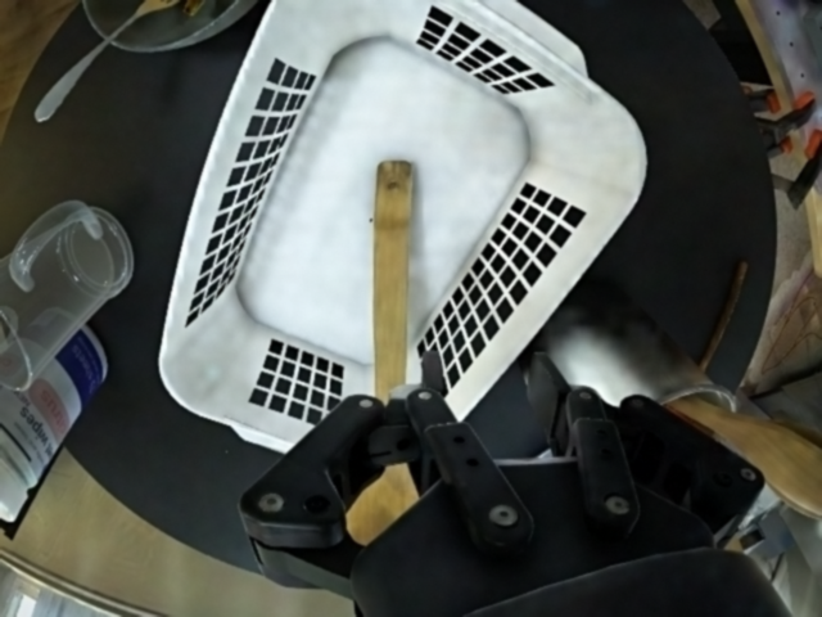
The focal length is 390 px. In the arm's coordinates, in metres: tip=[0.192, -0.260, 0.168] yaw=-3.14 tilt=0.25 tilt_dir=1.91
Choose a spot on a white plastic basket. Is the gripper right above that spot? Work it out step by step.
White plastic basket: at (306, 207)
Spot straight below the gripper: (440, 244)
Error right in the image ≈ -0.103 m
Error up in the image ≈ 0.030 m
Image right, in the arm's axes = (cos(yaw), sin(yaw)) = (cos(-3.14), sin(-3.14)) = (-1.000, -0.002)
Image up, in the arm's axes = (-sin(yaw), cos(yaw)) = (0.002, -1.000)
Move = error right * image right + error up * image up = -0.103 * (-1.000, -0.002) + 0.030 * (0.002, -1.000) = (0.103, -0.030) m
Target = tip + move = (0.192, -0.260) + (0.103, -0.030) = (0.295, -0.290) m
Length of the move = sqrt(0.103^2 + (-0.030)^2) = 0.107 m
Lined up (within 0.02 m)? 0.107 >= 0.02, so no
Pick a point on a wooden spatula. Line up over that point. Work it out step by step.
Wooden spatula: at (392, 320)
Spot straight below the gripper: (440, 244)
Error right in the image ≈ -0.039 m
Error up in the image ≈ -0.029 m
Image right, in the arm's axes = (cos(yaw), sin(yaw)) = (cos(-3.14), sin(-3.14)) = (-1.000, -0.002)
Image up, in the arm's axes = (-sin(yaw), cos(yaw)) = (0.002, -1.000)
Move = error right * image right + error up * image up = -0.039 * (-1.000, -0.002) + (-0.029) * (0.002, -1.000) = (0.039, 0.029) m
Target = tip + move = (0.192, -0.260) + (0.039, 0.029) = (0.231, -0.231) m
Length of the move = sqrt(0.039^2 + 0.029^2) = 0.049 m
Lined up already (within 0.02 m)? 0.049 >= 0.02, so no
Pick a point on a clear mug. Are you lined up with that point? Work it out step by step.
Clear mug: at (86, 270)
Spot straight below the gripper: (440, 244)
Error right in the image ≈ -0.273 m
Error up in the image ≈ 0.014 m, ignoring height (the point only appears below the landing spot because of the viewpoint)
Image right, in the arm's axes = (cos(yaw), sin(yaw)) = (cos(-3.14), sin(-3.14)) = (-1.000, -0.002)
Image up, in the arm's axes = (-sin(yaw), cos(yaw)) = (0.002, -1.000)
Move = error right * image right + error up * image up = -0.273 * (-1.000, -0.002) + 0.014 * (0.002, -1.000) = (0.273, -0.013) m
Target = tip + move = (0.192, -0.260) + (0.273, -0.013) = (0.465, -0.273) m
Length of the move = sqrt(0.273^2 + (-0.013)^2) = 0.273 m
Lined up (within 0.02 m)? 0.273 >= 0.02, so no
